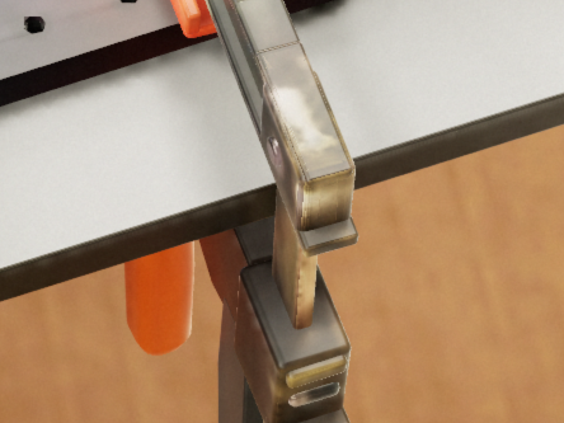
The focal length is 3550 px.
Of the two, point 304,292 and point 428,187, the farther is point 428,187.
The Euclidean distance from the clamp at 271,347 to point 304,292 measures 2.1cm.
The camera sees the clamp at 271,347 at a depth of 90.6cm.
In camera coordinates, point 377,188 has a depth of 183.5cm.
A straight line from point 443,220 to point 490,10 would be 91.7cm long.
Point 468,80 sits 90.2cm from the camera.
